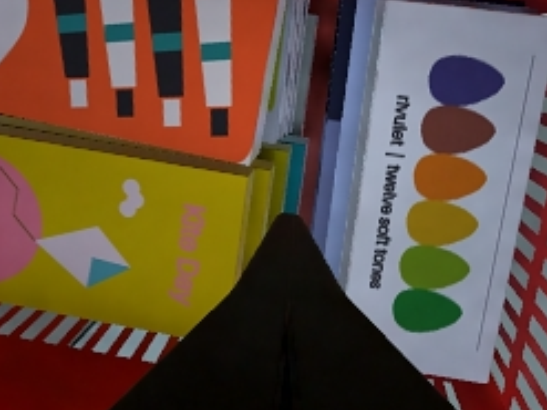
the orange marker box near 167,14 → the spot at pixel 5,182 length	14 centimeters.
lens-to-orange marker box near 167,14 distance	33 centimeters.
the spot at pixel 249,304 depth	8 centimeters.
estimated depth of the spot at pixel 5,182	36 centimeters.
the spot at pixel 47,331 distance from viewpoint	41 centimeters.
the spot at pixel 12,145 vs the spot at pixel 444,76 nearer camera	The spot at pixel 444,76.
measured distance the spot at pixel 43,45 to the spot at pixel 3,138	6 centimeters.
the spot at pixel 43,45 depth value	34 centimeters.
